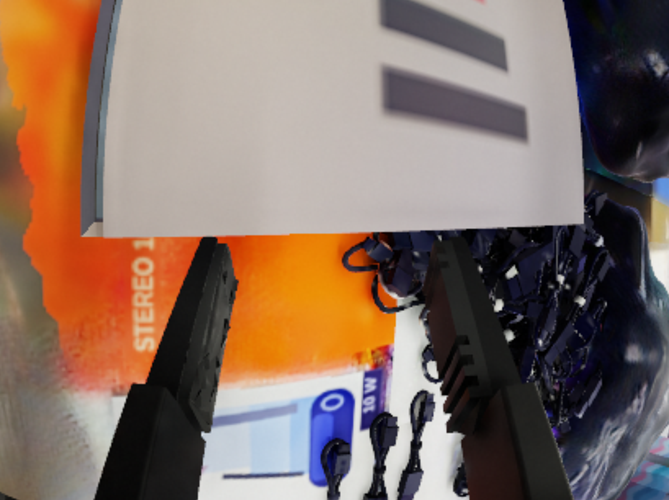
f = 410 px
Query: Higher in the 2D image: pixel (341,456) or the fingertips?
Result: the fingertips
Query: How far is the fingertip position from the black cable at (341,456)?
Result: 174 millimeters
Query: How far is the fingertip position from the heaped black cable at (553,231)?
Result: 204 millimeters
